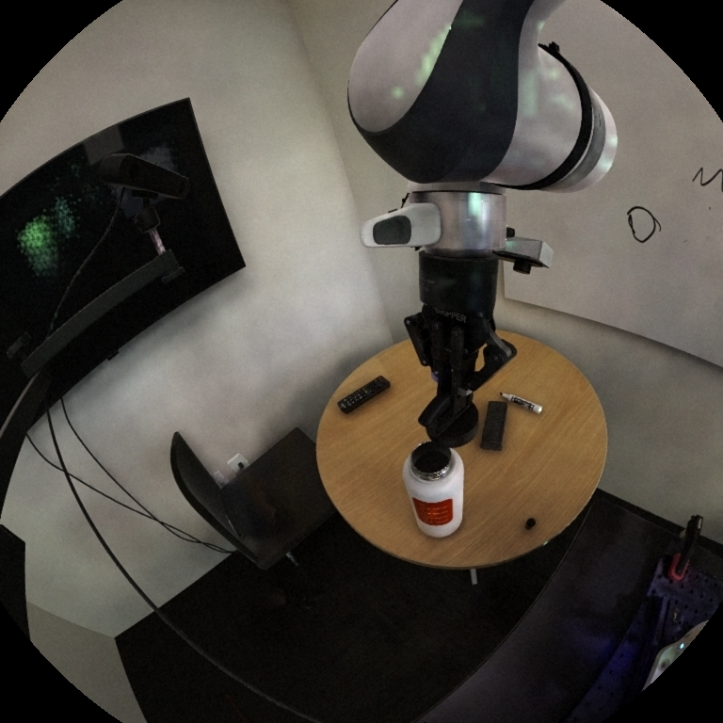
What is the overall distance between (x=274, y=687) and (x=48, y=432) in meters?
1.246

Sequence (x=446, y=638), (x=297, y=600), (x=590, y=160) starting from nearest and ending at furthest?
(x=590, y=160), (x=446, y=638), (x=297, y=600)

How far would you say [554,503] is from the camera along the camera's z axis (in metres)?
0.459

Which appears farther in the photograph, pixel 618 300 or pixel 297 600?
pixel 297 600

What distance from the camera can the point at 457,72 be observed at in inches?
2.48

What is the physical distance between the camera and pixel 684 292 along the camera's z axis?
0.390 meters

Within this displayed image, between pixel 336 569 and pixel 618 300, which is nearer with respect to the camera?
pixel 618 300

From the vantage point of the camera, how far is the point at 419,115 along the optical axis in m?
0.082

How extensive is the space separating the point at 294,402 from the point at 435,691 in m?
1.293

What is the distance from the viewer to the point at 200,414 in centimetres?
93.8

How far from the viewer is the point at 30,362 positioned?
0.614 ft

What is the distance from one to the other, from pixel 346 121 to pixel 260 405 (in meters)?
1.124

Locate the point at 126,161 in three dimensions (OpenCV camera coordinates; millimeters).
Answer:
(-219, -186, 171)

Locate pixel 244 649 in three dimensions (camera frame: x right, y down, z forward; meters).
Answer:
(-0.500, 1.228, 0.780)

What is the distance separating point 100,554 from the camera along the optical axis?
27.77 inches

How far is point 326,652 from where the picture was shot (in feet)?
2.480

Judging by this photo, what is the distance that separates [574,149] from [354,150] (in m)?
1.070

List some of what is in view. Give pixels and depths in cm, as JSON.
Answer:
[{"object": "black remote control", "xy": [350, 400], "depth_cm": 82.3}, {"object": "black duster", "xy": [490, 438], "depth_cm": 60.1}, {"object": "white bottle", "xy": [439, 490], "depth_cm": 37.2}]
